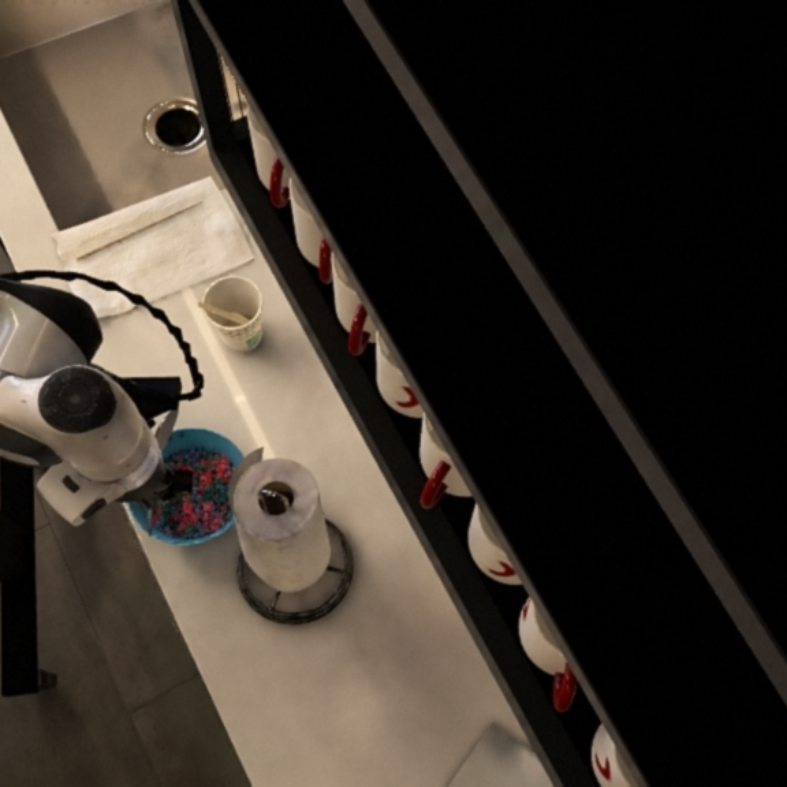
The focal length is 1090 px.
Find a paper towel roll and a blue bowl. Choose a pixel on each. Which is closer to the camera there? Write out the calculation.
Paper towel roll: pixel (286, 543), depth ≈ 131.7 cm
Blue bowl: pixel (235, 455), depth ≈ 161.6 cm
Depths: 131.7 < 161.6
Closer: paper towel roll
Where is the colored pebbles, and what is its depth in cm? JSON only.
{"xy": [189, 500], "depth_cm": 160.2}
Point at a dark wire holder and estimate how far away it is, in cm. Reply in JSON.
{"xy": [338, 595], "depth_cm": 158.1}
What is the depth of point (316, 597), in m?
1.597
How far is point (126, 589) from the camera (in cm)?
243.2
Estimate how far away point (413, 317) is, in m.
0.747
